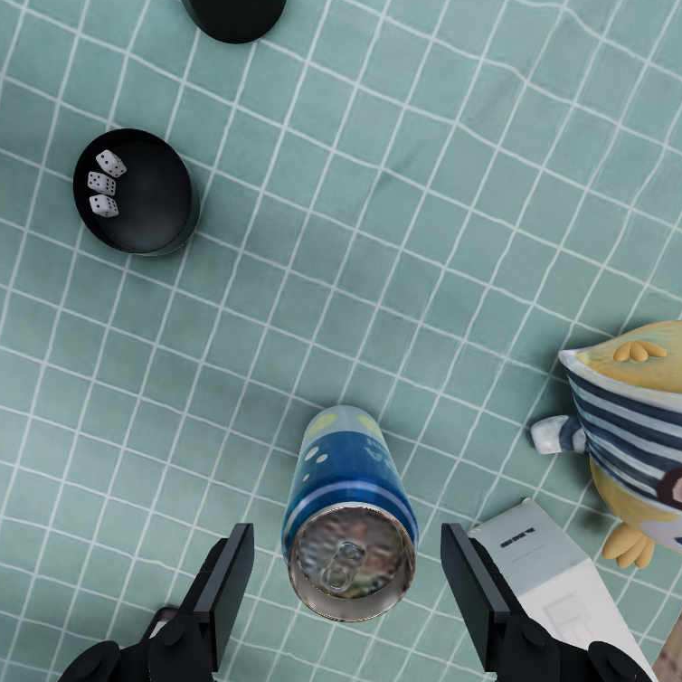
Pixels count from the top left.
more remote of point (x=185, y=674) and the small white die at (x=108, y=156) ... small white die at (x=108, y=156)
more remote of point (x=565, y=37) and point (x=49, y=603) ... point (x=49, y=603)
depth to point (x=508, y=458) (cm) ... 22.6
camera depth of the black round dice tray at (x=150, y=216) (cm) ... 19.4
